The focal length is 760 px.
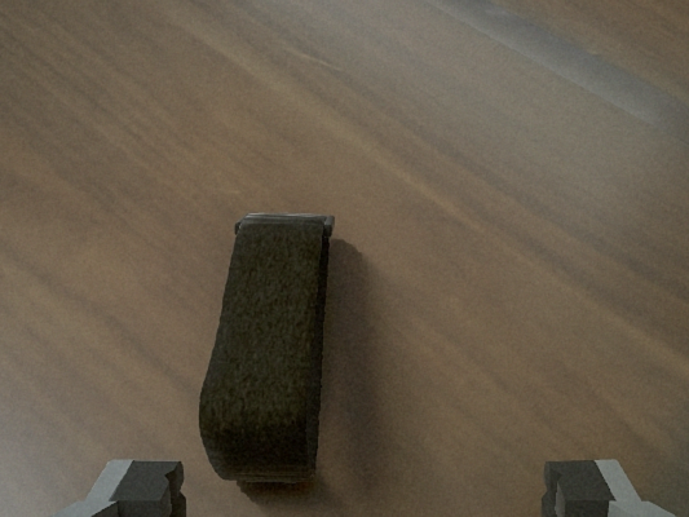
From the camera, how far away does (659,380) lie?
223mm

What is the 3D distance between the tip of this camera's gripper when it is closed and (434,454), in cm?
5.4

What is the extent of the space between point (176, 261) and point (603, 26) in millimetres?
199

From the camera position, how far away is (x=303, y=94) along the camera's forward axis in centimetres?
29.1

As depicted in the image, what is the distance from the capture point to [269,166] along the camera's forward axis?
27.2cm

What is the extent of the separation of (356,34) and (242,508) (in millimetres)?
193

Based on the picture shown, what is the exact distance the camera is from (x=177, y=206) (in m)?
0.262

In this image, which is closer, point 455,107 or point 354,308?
point 354,308

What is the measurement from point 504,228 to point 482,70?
0.252ft

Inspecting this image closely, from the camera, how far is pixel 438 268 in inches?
9.71

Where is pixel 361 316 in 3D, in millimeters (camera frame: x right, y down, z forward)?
(5, 18, 237)

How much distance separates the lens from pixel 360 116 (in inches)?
11.20

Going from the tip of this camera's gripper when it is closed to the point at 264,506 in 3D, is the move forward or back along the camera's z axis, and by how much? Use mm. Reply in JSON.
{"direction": "forward", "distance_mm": 42}

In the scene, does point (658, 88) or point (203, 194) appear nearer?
point (203, 194)

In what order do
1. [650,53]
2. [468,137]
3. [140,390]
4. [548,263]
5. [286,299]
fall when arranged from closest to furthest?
1. [286,299]
2. [140,390]
3. [548,263]
4. [468,137]
5. [650,53]

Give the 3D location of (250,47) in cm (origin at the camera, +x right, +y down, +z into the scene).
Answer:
(-3.8, -8.5, 30.7)

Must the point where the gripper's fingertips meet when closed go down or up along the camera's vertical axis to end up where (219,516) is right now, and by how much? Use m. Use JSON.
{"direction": "down", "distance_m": 0.020}

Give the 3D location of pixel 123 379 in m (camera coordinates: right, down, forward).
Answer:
(-0.066, 0.036, 0.227)

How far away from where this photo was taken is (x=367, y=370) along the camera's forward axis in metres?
0.227

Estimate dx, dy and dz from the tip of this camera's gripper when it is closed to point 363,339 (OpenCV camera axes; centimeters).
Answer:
(0.2, -2.4, 6.9)

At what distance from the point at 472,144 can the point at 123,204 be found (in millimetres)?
126

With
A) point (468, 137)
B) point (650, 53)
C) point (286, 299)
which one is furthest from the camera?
point (650, 53)

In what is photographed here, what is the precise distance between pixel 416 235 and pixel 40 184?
5.23 inches

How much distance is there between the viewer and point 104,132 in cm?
28.2

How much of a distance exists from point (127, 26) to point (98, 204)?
9.3 cm

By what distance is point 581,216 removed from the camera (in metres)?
0.257

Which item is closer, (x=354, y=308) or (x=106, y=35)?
(x=354, y=308)
